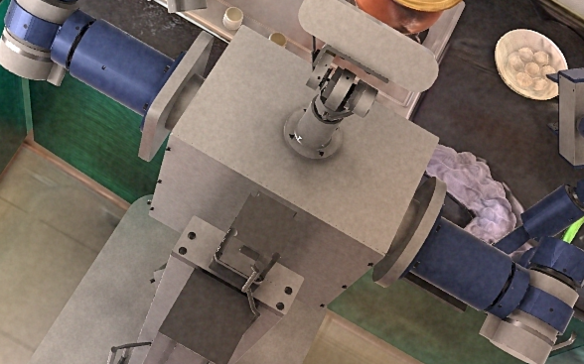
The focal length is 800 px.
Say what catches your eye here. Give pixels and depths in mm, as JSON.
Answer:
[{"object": "white plate", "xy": [511, 49], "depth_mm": 1747}]

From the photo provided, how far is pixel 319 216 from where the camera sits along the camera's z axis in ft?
2.967

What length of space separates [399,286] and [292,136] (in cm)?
99.8

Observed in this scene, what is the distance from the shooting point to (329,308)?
7.093ft

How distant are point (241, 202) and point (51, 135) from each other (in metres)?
1.224

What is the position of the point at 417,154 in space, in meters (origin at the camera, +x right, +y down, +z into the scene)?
(0.152, -0.033, 0.970)

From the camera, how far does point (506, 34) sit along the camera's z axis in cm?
172.4

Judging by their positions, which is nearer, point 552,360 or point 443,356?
point 552,360

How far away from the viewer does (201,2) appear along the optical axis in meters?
1.258

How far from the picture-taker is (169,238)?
1.822 meters

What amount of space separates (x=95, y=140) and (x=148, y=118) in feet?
3.382

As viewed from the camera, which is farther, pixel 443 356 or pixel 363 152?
pixel 443 356

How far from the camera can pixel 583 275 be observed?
101.8 cm

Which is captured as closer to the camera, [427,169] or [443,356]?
[427,169]

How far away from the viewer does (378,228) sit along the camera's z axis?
36.13 inches

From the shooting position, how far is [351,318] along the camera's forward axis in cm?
214.9

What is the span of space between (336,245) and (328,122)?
0.505 feet

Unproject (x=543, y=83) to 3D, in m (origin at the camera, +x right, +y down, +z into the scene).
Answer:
(0.536, -0.209, 1.717)
